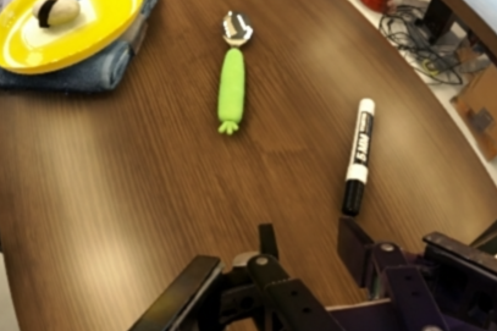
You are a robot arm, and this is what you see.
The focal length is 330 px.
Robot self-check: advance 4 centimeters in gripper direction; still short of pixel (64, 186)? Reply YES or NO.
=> YES
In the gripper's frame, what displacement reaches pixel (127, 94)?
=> left 13.6 centimeters / up 7.2 centimeters / forward 14.0 centimeters
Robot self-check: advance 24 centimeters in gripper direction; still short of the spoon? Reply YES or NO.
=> NO
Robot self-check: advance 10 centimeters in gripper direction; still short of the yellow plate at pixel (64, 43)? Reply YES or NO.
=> YES
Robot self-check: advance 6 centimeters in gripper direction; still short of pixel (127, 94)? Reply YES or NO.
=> YES
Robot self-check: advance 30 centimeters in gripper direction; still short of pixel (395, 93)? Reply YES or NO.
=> NO
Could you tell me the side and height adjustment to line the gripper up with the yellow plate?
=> left 20.6 centimeters / up 12.9 centimeters
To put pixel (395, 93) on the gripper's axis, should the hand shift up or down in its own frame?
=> up
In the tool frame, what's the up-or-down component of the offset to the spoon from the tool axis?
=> up 9.0 centimeters
